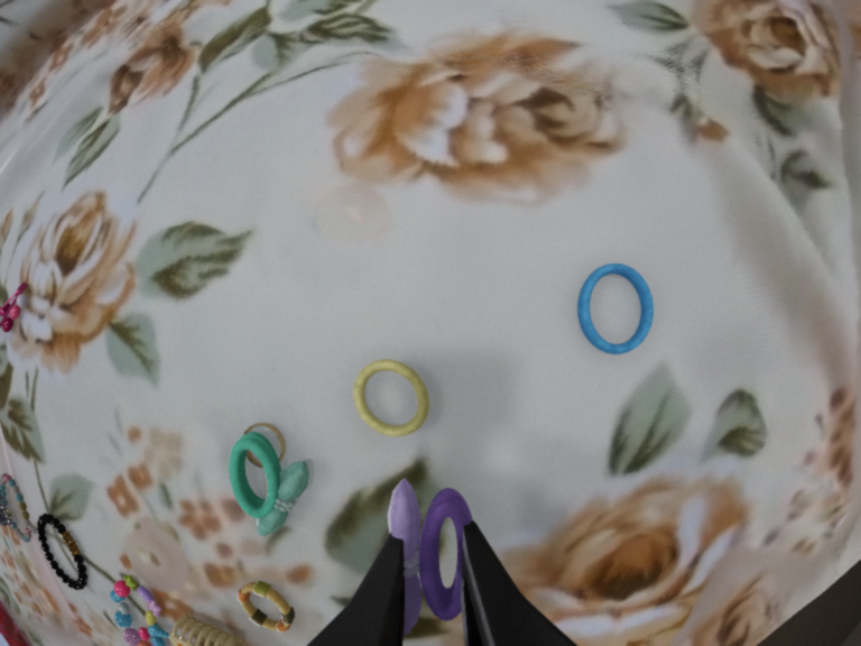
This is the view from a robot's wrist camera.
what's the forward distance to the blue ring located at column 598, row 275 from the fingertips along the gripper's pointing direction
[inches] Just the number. 3.3
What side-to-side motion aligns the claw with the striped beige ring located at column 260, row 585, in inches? 3.4 to the left
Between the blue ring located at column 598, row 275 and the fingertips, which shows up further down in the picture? the fingertips
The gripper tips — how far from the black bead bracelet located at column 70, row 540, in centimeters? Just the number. 27.1
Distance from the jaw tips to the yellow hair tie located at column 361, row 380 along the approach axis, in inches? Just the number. 2.6
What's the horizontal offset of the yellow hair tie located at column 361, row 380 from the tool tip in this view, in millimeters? 28 to the left
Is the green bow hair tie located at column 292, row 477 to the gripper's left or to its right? left
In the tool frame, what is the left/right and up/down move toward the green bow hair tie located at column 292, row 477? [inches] 2.3 to the left; 0.8 down
